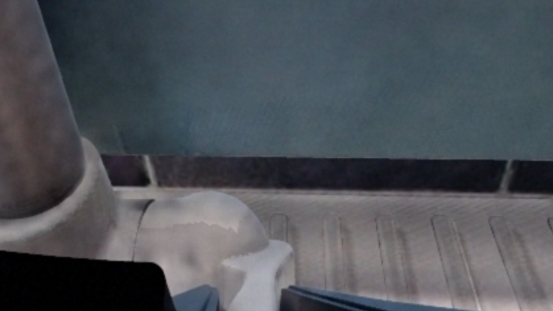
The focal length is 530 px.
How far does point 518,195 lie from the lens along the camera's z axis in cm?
20.4

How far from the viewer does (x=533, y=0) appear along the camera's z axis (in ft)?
0.369

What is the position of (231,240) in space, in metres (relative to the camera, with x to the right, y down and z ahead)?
(-0.011, 0.018, 0.121)

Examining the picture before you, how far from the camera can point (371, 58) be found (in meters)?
0.125

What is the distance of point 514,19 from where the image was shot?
11.6 cm

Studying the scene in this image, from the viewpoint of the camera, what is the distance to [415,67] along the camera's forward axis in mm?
127

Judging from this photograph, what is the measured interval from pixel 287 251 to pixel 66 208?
0.051 m

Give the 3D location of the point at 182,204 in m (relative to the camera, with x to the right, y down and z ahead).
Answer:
(-0.023, 0.011, 0.127)

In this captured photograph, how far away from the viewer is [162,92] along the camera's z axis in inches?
5.35

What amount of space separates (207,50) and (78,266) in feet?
0.365

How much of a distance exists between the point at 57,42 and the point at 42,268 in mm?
120

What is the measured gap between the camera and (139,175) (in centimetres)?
20.4

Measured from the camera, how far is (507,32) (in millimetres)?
119

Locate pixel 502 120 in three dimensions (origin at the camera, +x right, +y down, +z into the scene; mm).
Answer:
(55, -10, 141)

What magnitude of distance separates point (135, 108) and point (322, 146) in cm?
5.3

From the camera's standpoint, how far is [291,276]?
0.129m

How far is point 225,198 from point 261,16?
4.5 cm
